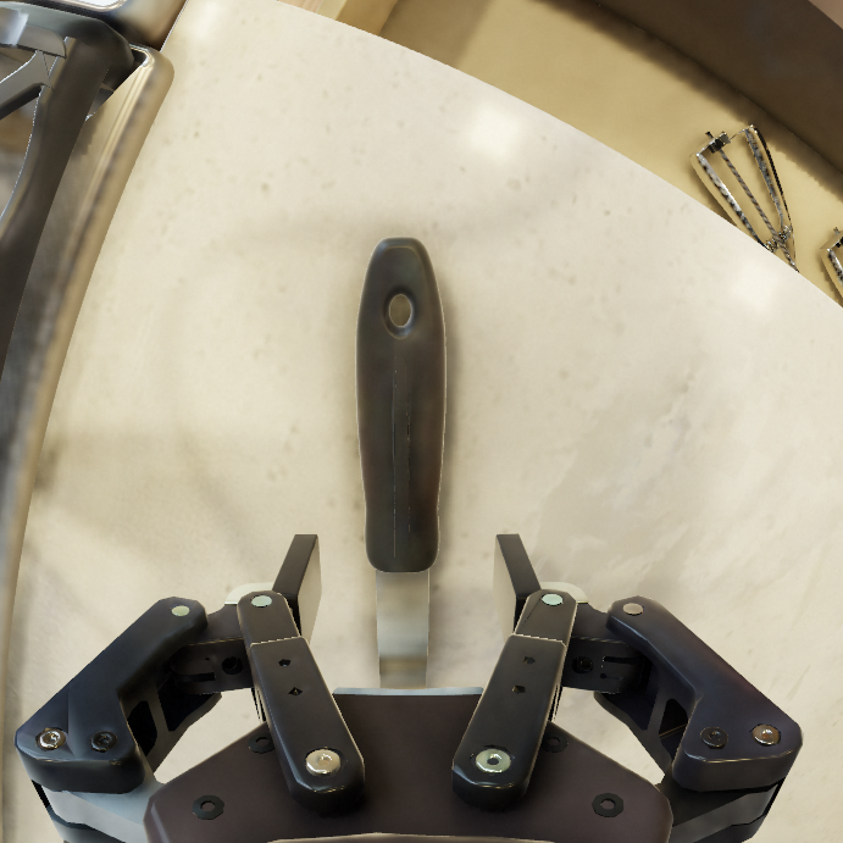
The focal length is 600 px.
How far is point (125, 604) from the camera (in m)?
0.237
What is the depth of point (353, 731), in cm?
9.3
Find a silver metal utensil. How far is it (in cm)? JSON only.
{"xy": [827, 256], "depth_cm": 37.5}
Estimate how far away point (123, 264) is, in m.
0.206
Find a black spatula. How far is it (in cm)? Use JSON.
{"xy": [408, 498], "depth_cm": 20.8}
